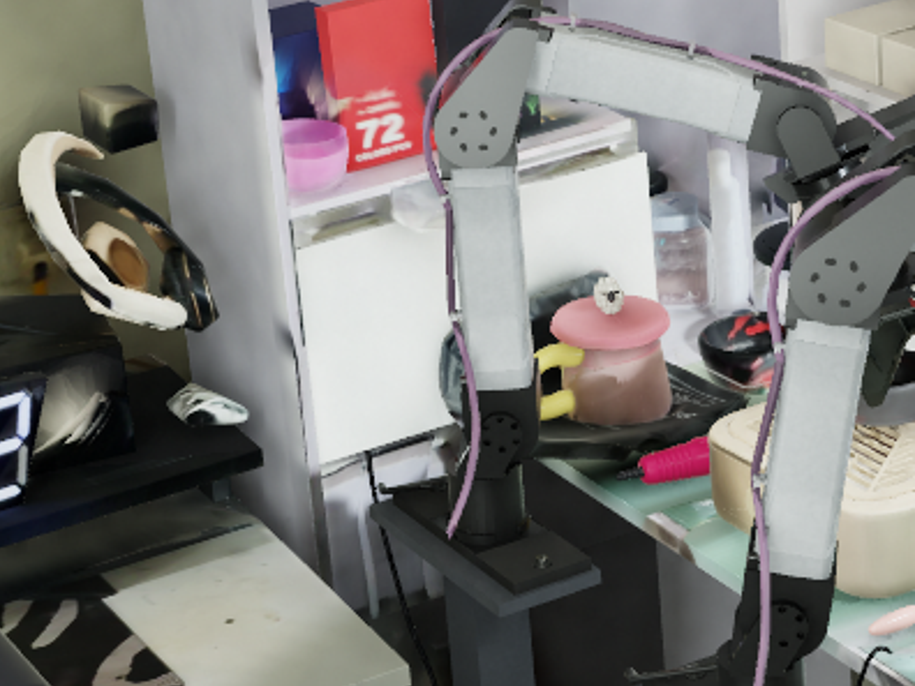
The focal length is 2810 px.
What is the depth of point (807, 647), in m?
1.964
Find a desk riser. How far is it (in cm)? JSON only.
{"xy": [186, 451], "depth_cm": 257.0}
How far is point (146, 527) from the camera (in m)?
2.614
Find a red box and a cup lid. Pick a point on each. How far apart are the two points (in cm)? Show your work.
Red box: at (368, 81), depth ≈ 254.7 cm
Cup lid: at (622, 319), depth ≈ 256.2 cm
Offset across the image ≈ 31.7 cm
Depth offset = 256.2 - 254.7 = 1.5 cm
Straight-line distance = sqrt(offset across the image^2 + depth offset^2) = sqrt(31.7^2 + 1.5^2) = 31.7 cm
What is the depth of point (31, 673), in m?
1.705
